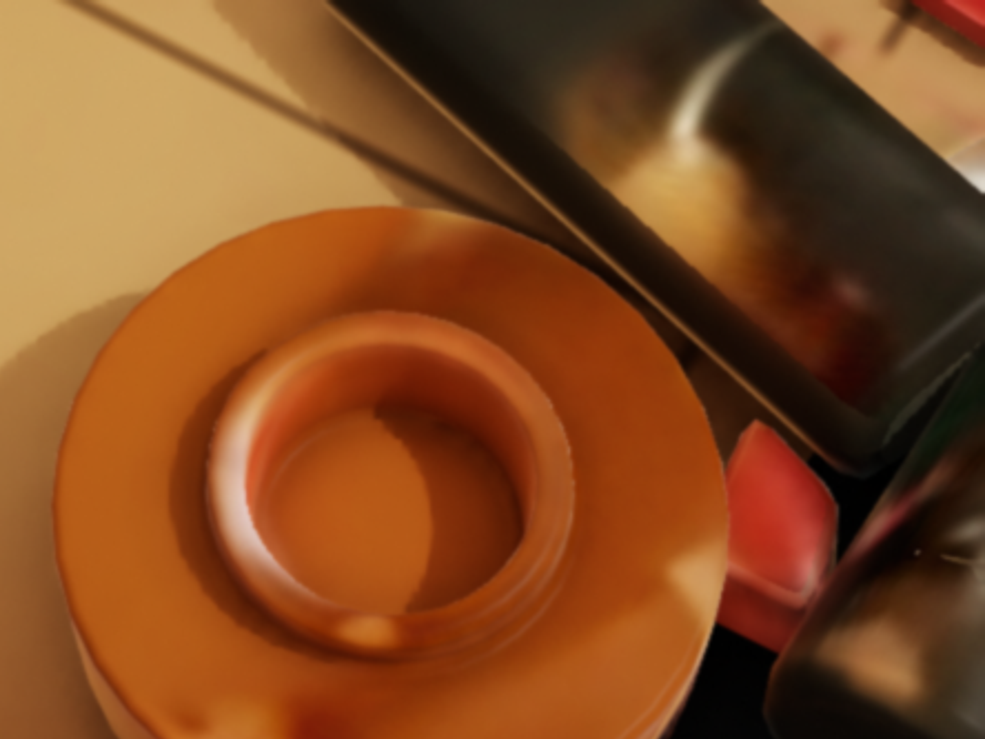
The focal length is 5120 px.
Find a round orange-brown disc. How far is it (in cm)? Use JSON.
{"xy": [424, 495], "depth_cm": 115.5}
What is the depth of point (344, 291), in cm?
115.8
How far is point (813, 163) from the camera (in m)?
1.165
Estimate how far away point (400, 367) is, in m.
1.147
